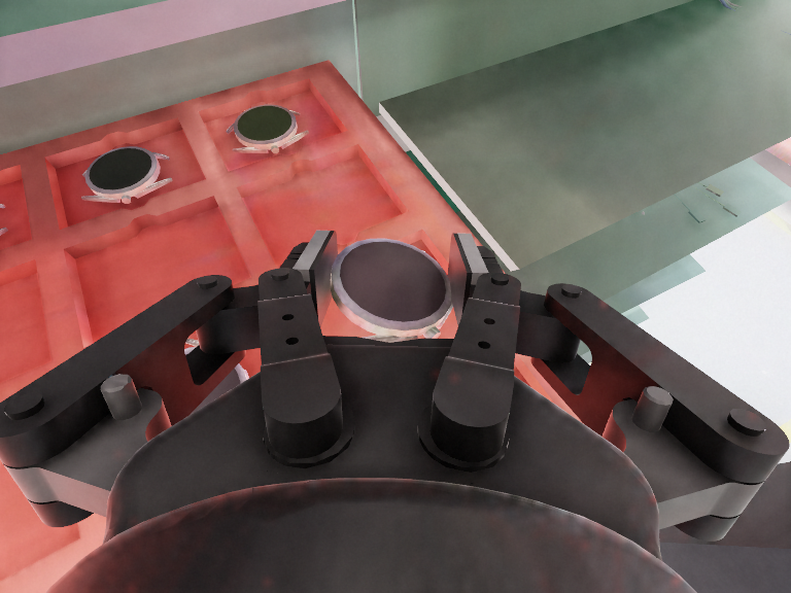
Question: Please report the left/right offset of the silver watch seen at 254,134 from the gripper.
a. left 10cm
b. right 10cm
Answer: a

Question: Up-down offset from the TCP line to the silver watch seen at 254,134, per the wrist camera?
a. down 2cm
b. up 2cm
Answer: b

Question: How much more forward travel do the fingers need to be level with the silver watch seen at 254,134?
a. 33cm
b. 17cm
c. 64cm
Answer: b

